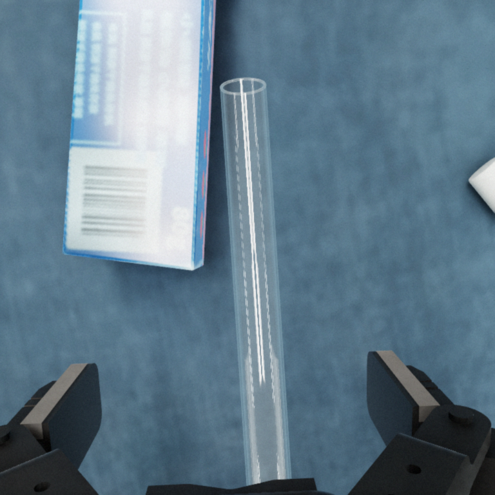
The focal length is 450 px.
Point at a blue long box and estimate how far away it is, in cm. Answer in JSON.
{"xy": [120, 186], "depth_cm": 15.7}
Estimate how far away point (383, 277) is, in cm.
21.0
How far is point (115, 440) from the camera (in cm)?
21.0
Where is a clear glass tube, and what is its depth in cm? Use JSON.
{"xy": [257, 376], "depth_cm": 19.0}
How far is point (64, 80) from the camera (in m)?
0.21
